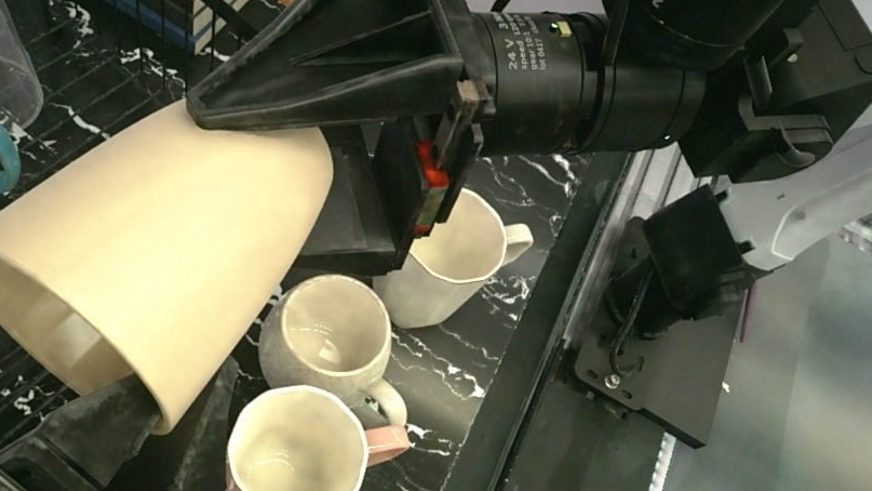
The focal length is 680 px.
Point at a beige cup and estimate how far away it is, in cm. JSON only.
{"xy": [103, 239], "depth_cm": 17.5}
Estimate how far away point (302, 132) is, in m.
0.22
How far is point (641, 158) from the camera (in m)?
0.74
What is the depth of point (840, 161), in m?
0.44
